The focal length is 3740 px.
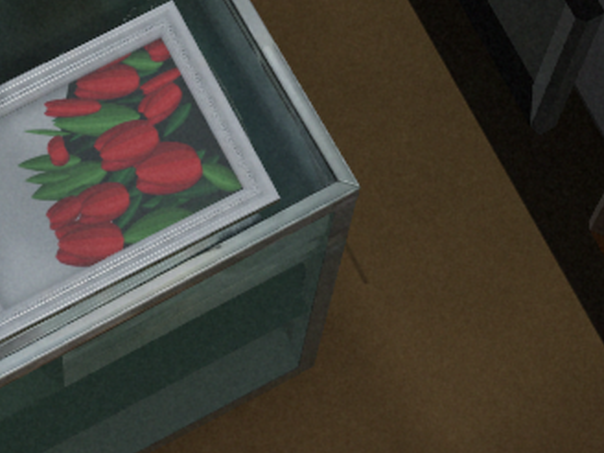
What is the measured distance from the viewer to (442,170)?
17.184 feet

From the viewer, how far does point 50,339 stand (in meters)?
4.061

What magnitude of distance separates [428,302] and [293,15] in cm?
45.3

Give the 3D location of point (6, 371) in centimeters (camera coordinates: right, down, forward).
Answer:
(-32.0, 15.7, 405.1)

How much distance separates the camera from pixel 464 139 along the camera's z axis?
5250mm

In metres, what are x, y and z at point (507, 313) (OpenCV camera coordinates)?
(0.285, 0.121, 5.195)

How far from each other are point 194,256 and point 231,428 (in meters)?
1.076

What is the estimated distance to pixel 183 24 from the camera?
4130 millimetres

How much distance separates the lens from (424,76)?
17.283 feet

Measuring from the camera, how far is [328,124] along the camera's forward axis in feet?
17.209

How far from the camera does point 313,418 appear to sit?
16.890 feet

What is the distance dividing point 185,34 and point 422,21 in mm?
1199

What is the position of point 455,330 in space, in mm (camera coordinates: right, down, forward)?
(213, 144, 5186)

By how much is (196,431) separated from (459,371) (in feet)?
1.226

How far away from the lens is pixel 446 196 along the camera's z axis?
5229 millimetres

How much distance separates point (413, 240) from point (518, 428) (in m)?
0.300

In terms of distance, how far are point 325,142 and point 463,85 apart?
1.163m

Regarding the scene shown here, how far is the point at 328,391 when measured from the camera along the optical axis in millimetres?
5158
